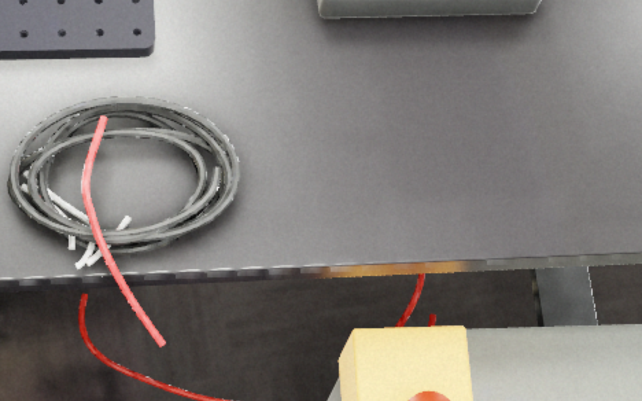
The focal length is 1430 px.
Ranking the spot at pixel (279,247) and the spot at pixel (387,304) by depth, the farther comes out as the spot at pixel (387,304).
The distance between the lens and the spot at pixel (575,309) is 1.66 m.
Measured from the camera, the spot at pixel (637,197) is 1.00 m away.
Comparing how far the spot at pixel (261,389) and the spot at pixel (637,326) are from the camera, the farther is the spot at pixel (261,389).
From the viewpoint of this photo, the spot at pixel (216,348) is 1.67 m away.
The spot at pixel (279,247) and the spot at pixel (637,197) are 0.25 m apart.
